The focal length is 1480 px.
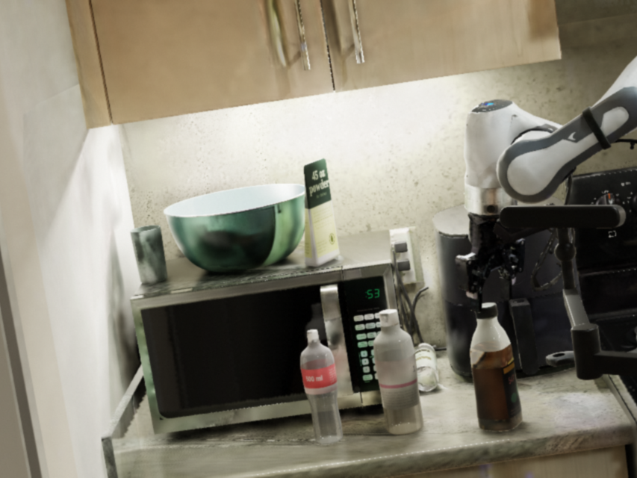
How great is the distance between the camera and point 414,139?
9.761 ft

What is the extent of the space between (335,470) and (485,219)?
489 millimetres

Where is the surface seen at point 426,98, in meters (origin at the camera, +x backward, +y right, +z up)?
(-2.958, 0.215, 0.280)

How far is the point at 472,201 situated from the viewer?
7.873 feet

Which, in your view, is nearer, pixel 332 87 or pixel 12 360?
pixel 12 360

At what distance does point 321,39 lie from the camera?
264.6 centimetres

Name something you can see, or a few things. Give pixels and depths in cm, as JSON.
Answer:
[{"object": "brown bottle", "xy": [505, 403], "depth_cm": 249.5}, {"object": "plastic bottle", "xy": [325, 390], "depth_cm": 255.5}, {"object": "green bowl", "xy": [216, 236], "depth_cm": 269.3}]

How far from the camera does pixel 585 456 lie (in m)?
2.493

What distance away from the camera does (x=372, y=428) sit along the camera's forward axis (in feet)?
8.634

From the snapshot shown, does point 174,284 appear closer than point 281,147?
Yes

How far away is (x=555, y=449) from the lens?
245.9 centimetres

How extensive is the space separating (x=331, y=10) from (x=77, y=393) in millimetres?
816

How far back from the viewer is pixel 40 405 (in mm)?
2137

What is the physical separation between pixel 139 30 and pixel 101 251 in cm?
40.2

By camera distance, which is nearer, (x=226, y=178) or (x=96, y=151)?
(x=96, y=151)

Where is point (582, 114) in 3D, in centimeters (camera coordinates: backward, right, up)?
(-222.7, 39.8, 18.8)

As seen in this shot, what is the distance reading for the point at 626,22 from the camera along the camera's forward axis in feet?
9.577

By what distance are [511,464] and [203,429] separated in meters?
0.611
